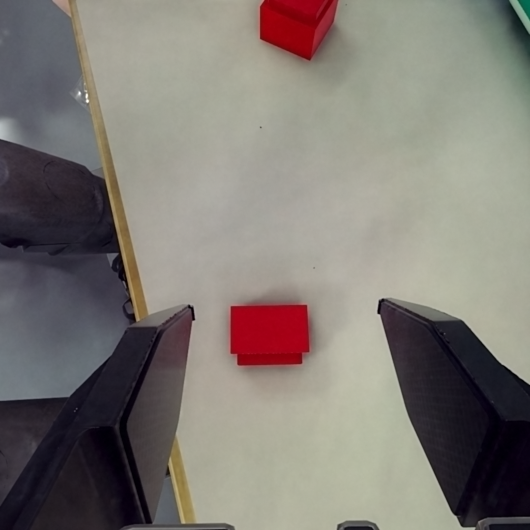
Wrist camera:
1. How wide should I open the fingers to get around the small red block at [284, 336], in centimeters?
Approx. 3.1 centimeters.
